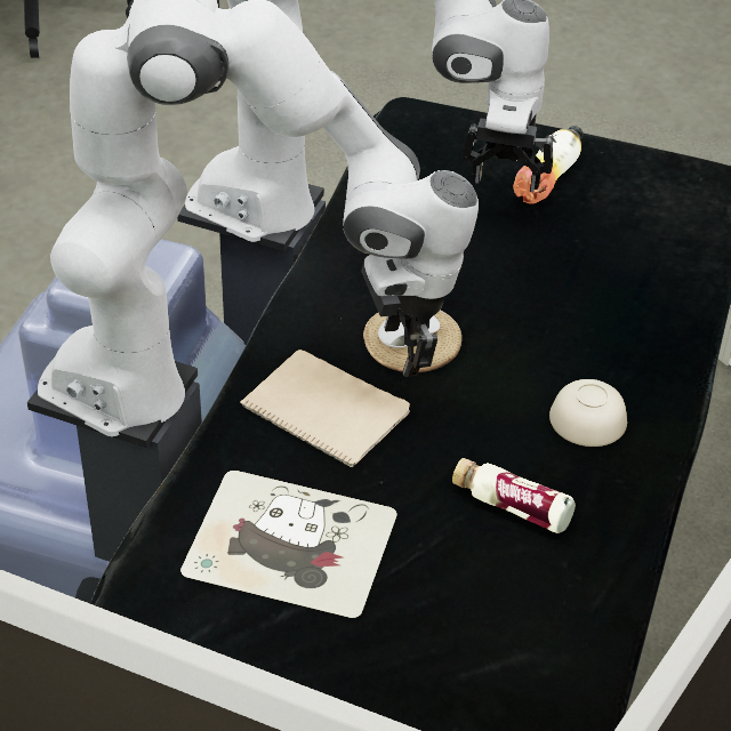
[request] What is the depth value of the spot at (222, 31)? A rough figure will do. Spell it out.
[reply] One hundred ninety-seven centimetres
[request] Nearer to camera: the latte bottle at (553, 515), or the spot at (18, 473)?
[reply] The latte bottle at (553, 515)
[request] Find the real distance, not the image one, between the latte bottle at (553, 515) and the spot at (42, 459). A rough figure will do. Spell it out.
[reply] One hundred one centimetres
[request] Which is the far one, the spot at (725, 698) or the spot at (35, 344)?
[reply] The spot at (35, 344)
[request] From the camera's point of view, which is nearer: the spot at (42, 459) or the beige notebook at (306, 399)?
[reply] The beige notebook at (306, 399)
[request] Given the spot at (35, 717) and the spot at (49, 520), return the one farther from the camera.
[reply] The spot at (49, 520)
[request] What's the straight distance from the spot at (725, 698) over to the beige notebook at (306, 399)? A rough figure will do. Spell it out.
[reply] One hundred forty centimetres
